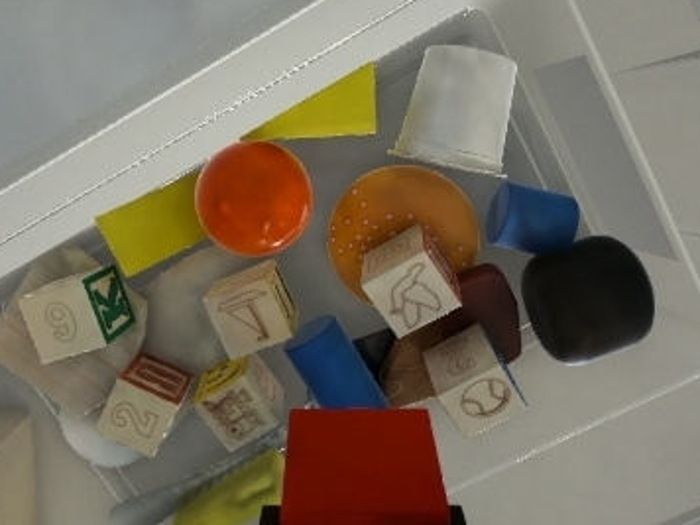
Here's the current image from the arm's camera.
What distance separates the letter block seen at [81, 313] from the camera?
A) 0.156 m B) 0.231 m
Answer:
B)
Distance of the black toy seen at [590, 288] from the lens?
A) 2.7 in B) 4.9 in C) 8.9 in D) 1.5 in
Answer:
C)
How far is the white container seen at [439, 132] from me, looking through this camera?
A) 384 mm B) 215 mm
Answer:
B)
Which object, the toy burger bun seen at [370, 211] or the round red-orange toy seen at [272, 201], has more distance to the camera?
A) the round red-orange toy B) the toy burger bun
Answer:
B)
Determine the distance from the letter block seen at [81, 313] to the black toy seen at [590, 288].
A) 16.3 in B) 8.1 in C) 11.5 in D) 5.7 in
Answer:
B)
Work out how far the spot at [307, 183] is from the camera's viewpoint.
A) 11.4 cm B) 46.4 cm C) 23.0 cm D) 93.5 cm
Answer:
C)
